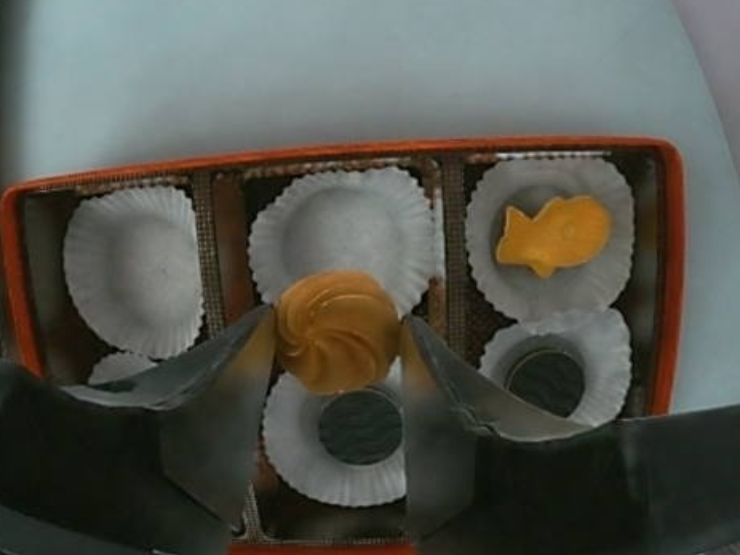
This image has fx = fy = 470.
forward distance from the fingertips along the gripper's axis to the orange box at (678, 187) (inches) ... 2.5
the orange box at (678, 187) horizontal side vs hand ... right
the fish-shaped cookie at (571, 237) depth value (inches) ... 8.4
